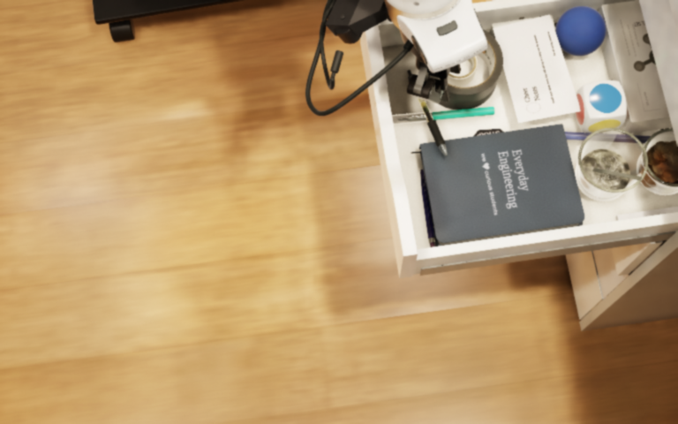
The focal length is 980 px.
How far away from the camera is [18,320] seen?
168.4 cm

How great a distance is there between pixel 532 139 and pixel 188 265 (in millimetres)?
735

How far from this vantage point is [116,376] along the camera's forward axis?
1.651 meters

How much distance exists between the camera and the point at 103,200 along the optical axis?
68.84 inches

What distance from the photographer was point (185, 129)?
1789 millimetres

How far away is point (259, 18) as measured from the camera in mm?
1857

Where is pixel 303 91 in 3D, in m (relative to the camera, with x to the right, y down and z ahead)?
(-0.066, -0.223, 1.809)

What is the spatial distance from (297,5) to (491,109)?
2.402 feet

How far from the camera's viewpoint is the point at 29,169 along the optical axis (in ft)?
5.806

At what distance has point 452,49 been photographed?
986mm

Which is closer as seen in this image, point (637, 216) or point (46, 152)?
point (637, 216)

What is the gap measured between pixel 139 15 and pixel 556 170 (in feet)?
2.924

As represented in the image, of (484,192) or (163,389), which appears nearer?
(484,192)

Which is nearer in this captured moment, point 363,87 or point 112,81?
point 363,87

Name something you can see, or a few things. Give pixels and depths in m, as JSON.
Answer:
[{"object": "white box", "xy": [540, 94], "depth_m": 1.215}]

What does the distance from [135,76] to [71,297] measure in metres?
0.429

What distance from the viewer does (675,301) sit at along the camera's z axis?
1.512 m

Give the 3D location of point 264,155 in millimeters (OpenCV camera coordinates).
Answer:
(-135, -102, 1771)
